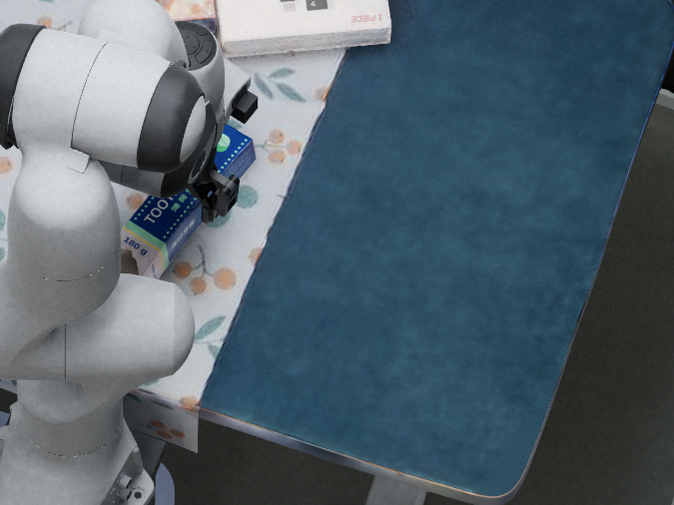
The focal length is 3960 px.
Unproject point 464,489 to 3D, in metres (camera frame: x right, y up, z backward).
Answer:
(0.140, -0.259, -4.329)

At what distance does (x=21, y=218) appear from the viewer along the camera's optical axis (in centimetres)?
376.1

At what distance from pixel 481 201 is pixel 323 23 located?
0.279 metres

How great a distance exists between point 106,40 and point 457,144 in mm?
824

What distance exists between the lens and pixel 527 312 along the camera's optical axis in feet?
14.552

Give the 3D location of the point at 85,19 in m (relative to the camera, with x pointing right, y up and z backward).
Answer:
(-0.243, 0.225, -3.828)

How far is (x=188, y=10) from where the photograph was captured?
14.957 ft

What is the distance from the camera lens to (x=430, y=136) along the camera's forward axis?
4.537 m

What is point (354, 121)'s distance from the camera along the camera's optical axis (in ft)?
14.901

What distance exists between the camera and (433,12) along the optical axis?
461.6 cm

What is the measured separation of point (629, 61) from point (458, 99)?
0.679 feet

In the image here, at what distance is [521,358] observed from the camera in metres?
4.408

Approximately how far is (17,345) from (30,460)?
0.913 feet

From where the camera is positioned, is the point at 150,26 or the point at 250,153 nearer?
the point at 150,26

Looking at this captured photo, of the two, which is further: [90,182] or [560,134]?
[560,134]

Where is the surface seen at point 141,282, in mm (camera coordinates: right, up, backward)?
(-197, -31, -3985)

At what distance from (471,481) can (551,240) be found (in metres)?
0.317

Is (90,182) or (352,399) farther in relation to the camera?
(352,399)

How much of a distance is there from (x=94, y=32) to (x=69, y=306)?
270mm

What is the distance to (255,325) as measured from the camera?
4.412 meters

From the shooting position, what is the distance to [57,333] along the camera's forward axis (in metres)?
3.953
